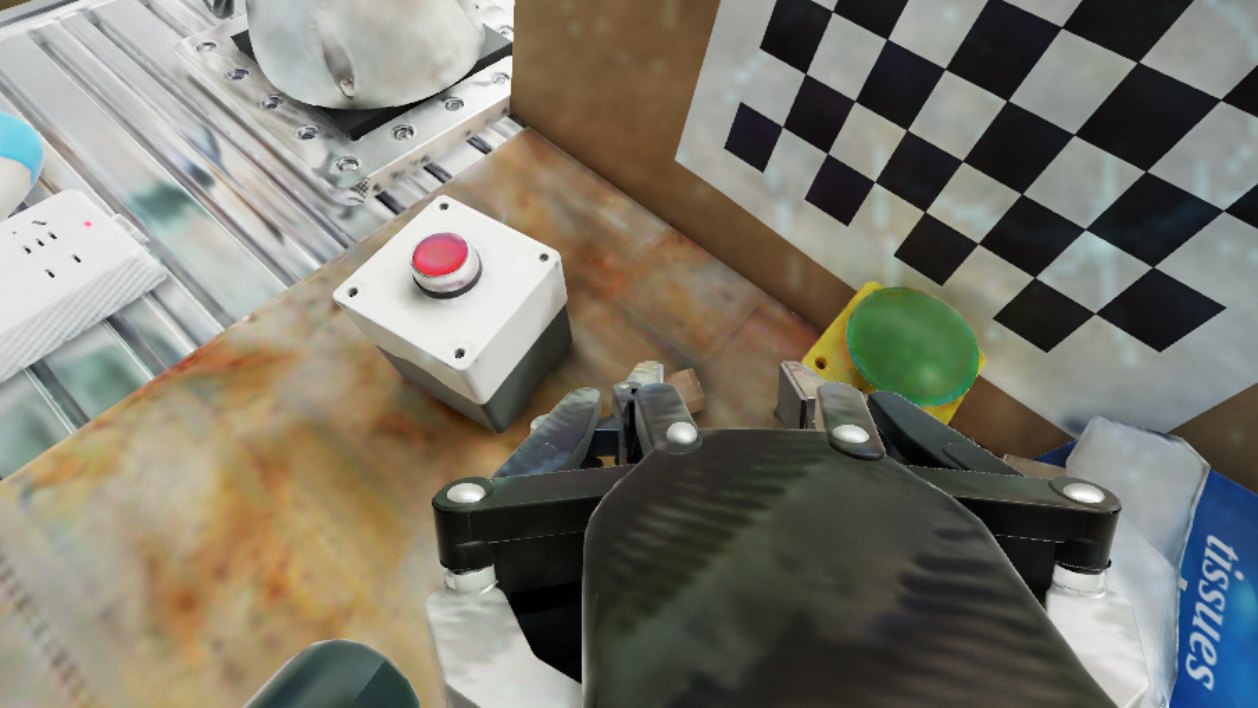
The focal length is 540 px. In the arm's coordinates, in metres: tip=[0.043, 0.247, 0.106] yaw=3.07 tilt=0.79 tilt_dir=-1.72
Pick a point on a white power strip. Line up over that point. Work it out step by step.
White power strip: at (52, 286)
Where the gripper would land: (689, 464)
Offset right in the picture: about -0.345 m
Offset up in the picture: about 0.079 m
Picture right, in the arm's axes = (cos(yaw), sin(yaw)) = (cos(3.07), sin(3.07)) = (-0.997, 0.072)
Picture up, in the arm's axes = (-sin(yaw), cos(yaw)) = (-0.072, -0.997)
Move = offset right * picture right + offset up * picture up = -0.345 * (-0.997, 0.072) + 0.079 * (-0.072, -0.997) = (0.338, -0.104) m
New position = tip + move = (0.043, 0.247) + (0.338, -0.104) = (0.381, 0.143) m
Distance to move = sqrt(0.338^2 + (-0.104)^2) = 0.354 m
Already lined up (within 0.02 m)? 0.354 >= 0.02, so no
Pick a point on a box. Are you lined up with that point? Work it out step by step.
Box: at (421, 297)
Where the gripper would land: (689, 464)
Offset right in the picture: about -0.128 m
Offset up in the picture: about 0.048 m
Picture right, in the arm's axes = (cos(yaw), sin(yaw)) = (cos(3.07), sin(3.07)) = (-0.997, 0.072)
Picture up, in the arm's axes = (-sin(yaw), cos(yaw)) = (-0.072, -0.997)
Move = offset right * picture right + offset up * picture up = -0.128 * (-0.997, 0.072) + 0.048 * (-0.072, -0.997) = (0.124, -0.057) m
New position = tip + move = (0.043, 0.247) + (0.124, -0.057) = (0.167, 0.190) m
Distance to move = sqrt(0.124^2 + (-0.057)^2) = 0.136 m
Lined up (within 0.02 m)? 0.136 >= 0.02, so no
